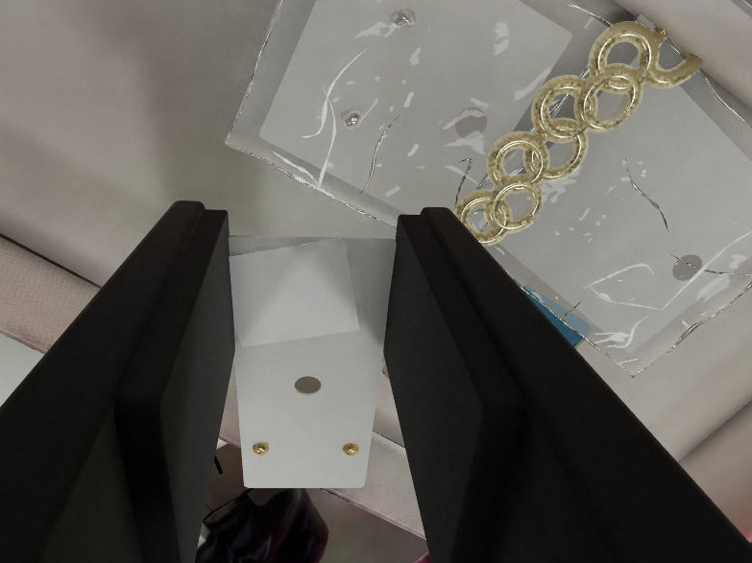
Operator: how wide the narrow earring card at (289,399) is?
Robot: 2.3 cm
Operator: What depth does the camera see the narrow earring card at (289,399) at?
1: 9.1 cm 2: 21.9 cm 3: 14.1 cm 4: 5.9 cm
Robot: 1
